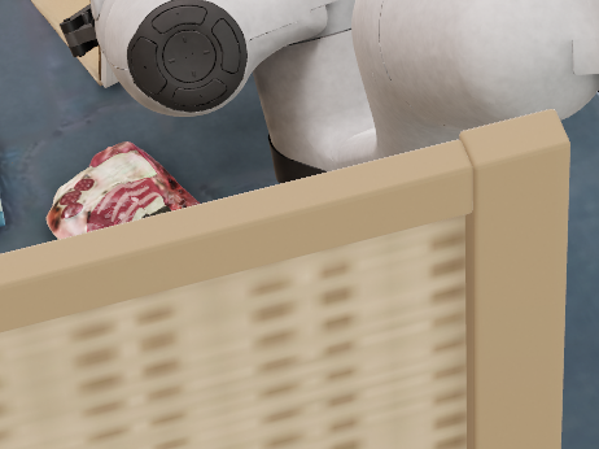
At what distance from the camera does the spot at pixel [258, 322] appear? 112.5 cm.
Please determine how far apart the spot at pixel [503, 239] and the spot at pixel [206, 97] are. 87.4 cm.
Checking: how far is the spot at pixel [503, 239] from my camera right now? 111.2 cm.
